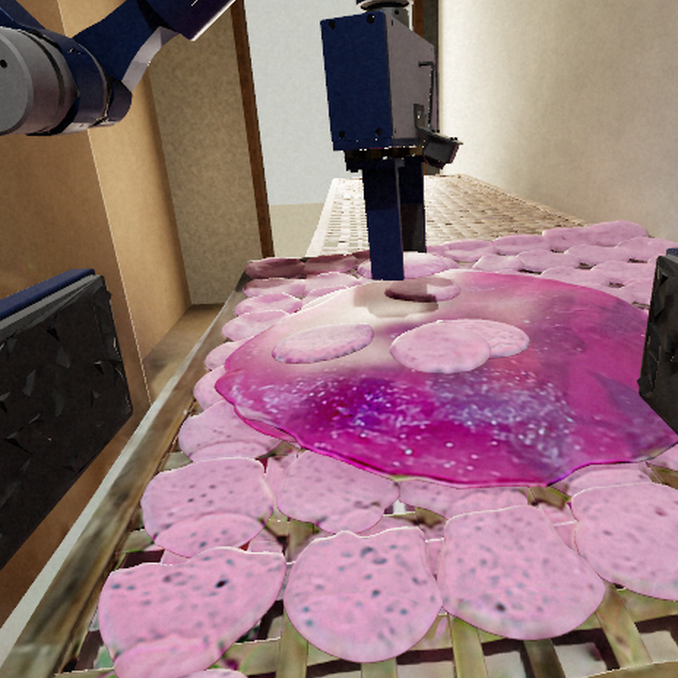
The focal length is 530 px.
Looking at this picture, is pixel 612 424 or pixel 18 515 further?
pixel 612 424

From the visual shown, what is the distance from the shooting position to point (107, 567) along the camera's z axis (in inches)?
11.16

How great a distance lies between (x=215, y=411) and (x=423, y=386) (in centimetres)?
15.6

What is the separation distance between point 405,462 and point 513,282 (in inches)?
12.94

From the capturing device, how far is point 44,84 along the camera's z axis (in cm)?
33.9

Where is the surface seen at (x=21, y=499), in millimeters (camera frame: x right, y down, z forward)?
(-37, 19, 68)

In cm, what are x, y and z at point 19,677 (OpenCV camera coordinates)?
(-12.3, 13.1, 22.8)

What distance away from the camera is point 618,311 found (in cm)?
46.1

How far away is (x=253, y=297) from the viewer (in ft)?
2.16

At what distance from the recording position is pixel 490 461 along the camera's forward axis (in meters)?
0.30

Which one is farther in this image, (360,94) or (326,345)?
(326,345)

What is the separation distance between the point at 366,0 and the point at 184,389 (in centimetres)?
32.8

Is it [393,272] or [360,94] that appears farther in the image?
[393,272]

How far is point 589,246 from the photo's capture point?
0.72 m

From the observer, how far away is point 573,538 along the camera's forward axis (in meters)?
0.26

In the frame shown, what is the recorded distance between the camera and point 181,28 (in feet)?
1.26

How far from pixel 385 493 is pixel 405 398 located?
0.07 m
